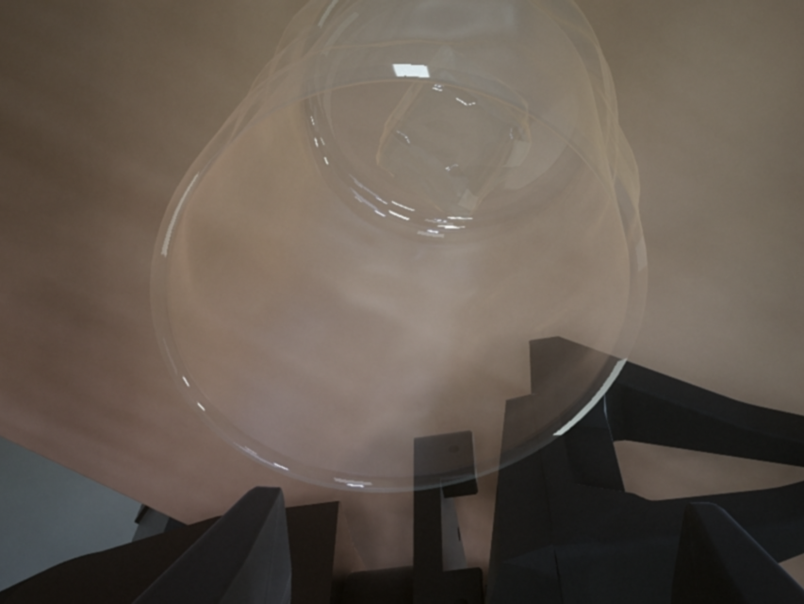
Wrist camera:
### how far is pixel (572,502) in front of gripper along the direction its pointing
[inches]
Approximately 2.4 inches

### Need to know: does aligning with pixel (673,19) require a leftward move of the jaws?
No

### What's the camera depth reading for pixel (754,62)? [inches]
Approximately 8.5 inches

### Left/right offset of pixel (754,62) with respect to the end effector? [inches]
Right by 2.1 inches

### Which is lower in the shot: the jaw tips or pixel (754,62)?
The jaw tips

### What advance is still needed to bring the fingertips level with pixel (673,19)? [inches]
Approximately 5.3 inches

